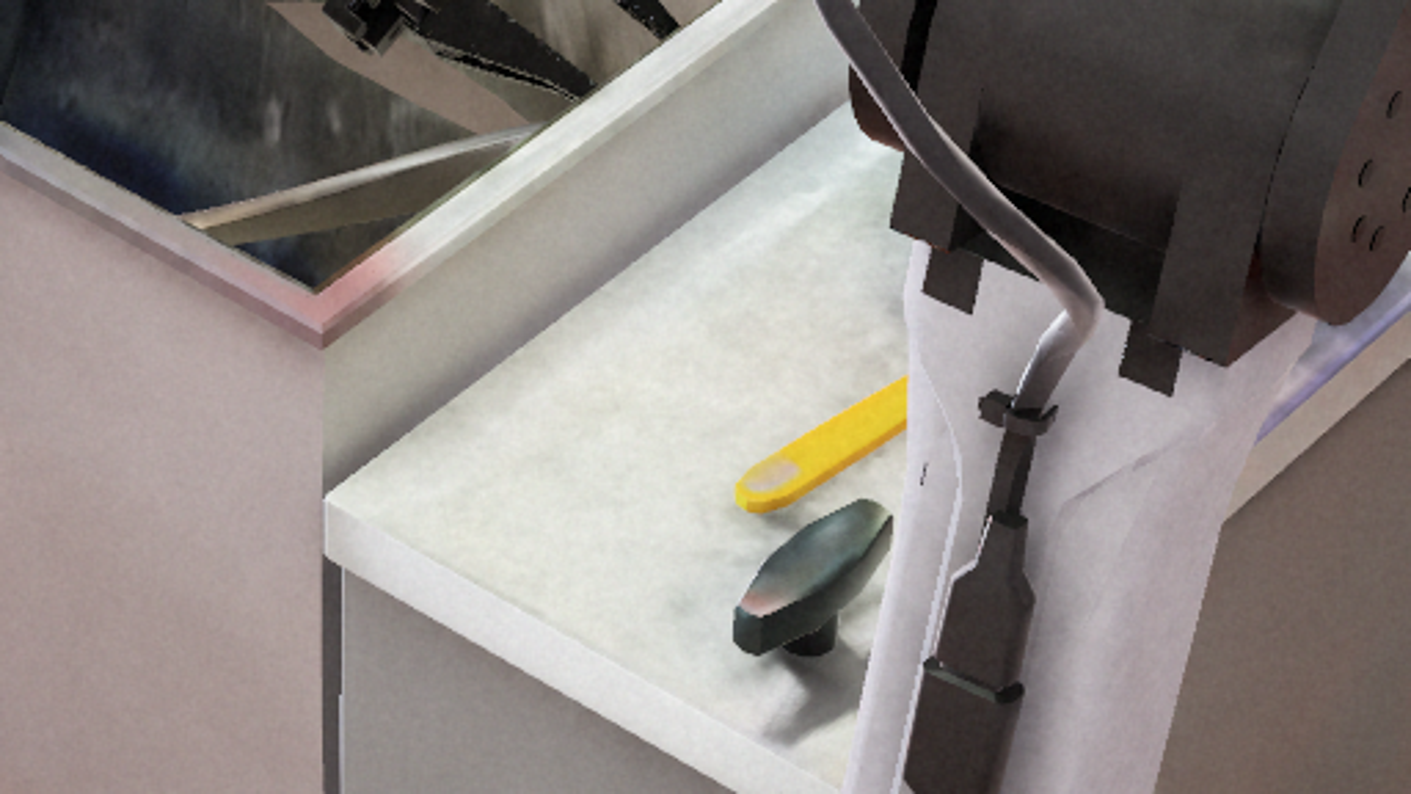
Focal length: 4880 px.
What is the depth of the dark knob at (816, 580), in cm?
129.8
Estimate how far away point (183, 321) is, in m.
1.343
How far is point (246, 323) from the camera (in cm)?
132.5
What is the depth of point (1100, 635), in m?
0.862
